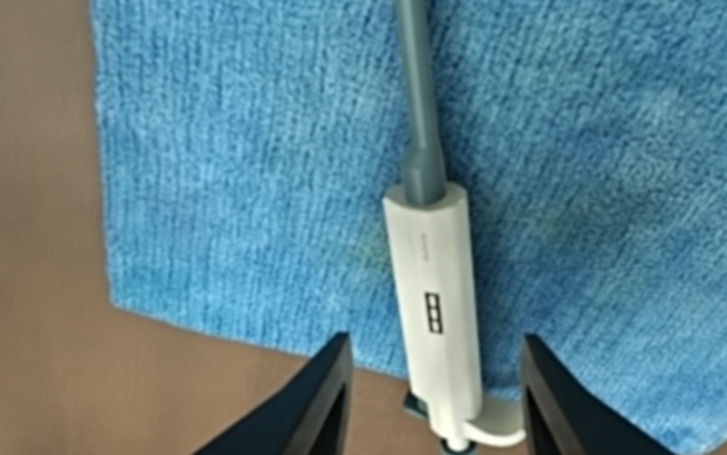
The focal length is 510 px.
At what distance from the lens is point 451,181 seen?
0.185 m

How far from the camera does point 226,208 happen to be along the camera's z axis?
0.211 m

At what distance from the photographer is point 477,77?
165mm

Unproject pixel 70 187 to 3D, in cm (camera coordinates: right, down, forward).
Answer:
(-11.1, -1.4, 22.3)

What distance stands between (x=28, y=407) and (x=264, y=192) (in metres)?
0.216

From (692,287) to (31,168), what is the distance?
0.876ft

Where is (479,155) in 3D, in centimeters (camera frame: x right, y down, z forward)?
(4.4, -2.5, 17.8)

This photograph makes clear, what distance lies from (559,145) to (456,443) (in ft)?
0.494

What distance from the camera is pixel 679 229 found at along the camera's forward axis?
0.178 m

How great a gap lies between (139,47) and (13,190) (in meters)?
0.091

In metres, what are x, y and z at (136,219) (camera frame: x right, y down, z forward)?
(-0.087, -0.002, 0.222)

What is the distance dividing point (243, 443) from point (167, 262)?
0.150m

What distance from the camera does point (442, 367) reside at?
20.1cm

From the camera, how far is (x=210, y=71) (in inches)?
7.17

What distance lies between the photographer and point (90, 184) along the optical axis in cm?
22.0

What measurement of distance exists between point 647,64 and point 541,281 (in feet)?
0.299

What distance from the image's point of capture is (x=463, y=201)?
0.169 metres

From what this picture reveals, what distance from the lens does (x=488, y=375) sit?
23.6 cm
